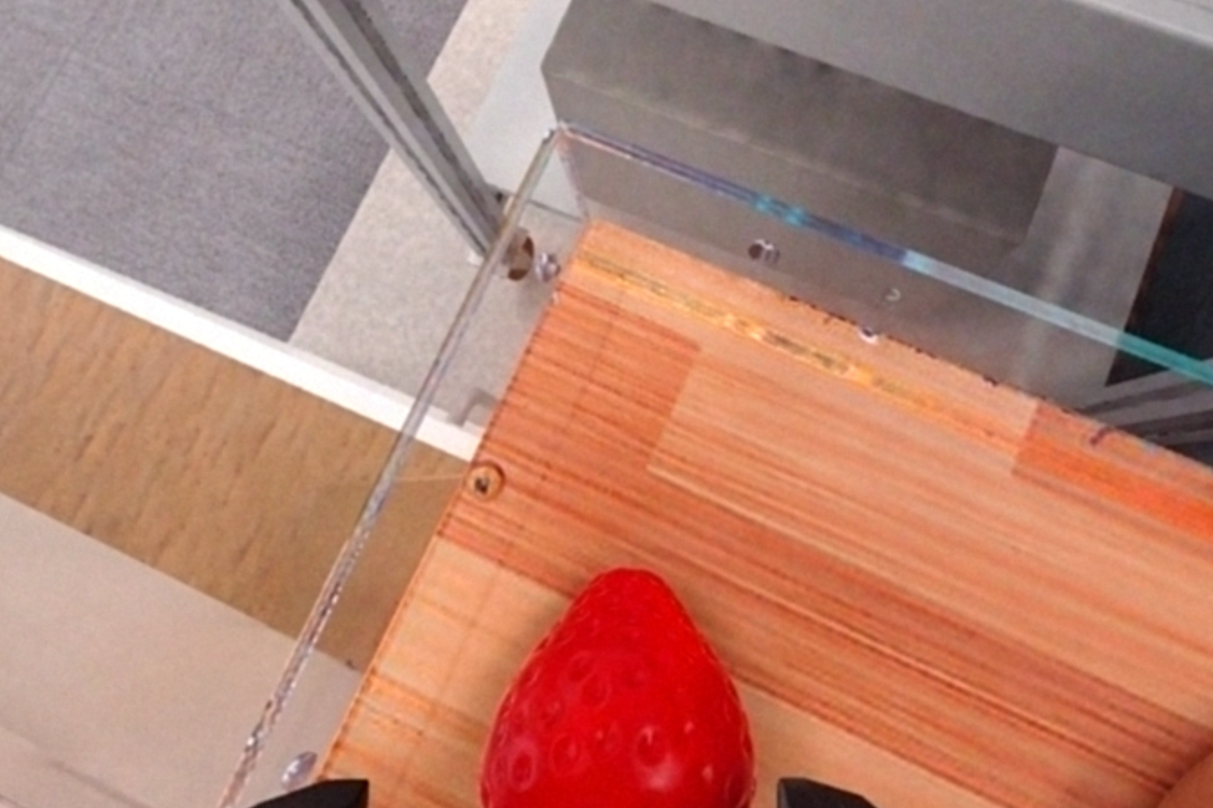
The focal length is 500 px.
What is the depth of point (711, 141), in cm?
35.3
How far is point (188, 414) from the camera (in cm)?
23.3
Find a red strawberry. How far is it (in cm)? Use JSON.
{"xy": [640, 779], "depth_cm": 6.3}
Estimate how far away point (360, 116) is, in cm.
72.0
